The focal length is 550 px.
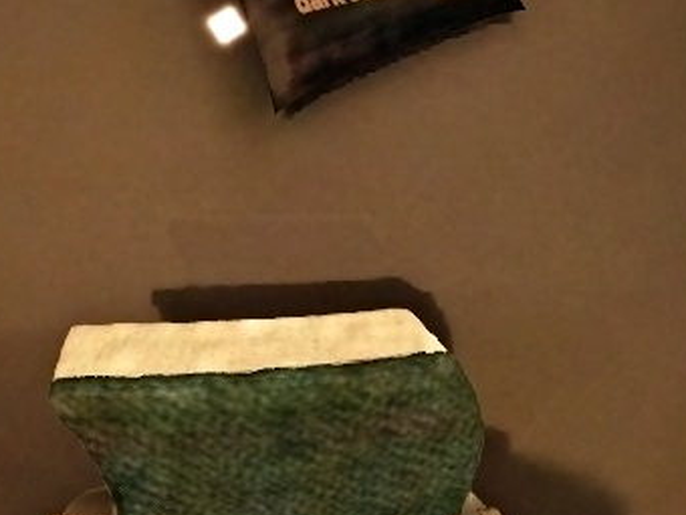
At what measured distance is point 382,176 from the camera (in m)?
0.144

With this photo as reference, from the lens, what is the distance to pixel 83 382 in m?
0.082

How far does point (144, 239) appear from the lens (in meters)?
0.144

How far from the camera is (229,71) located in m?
0.133

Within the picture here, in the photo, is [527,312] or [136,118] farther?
[527,312]

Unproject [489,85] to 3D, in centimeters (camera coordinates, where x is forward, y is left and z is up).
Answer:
(13.9, -4.0, 4.5)

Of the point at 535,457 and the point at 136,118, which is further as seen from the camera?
the point at 535,457

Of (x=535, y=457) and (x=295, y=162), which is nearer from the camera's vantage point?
(x=295, y=162)

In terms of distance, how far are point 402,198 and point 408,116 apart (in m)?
0.022

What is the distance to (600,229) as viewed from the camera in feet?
0.504

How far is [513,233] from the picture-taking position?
15.2 cm

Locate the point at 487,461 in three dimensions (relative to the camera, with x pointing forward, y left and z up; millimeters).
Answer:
(175, -51, -69)

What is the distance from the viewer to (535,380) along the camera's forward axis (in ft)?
0.548

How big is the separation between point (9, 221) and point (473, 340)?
0.468 ft

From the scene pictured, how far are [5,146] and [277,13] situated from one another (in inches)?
3.38

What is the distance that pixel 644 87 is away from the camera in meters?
0.142

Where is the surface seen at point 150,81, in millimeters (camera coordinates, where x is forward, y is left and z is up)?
(132, 49, 46)

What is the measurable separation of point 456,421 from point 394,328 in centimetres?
2.1

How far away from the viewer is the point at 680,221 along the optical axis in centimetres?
15.5

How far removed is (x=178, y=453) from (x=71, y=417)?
2.0 cm

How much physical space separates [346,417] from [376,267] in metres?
0.065
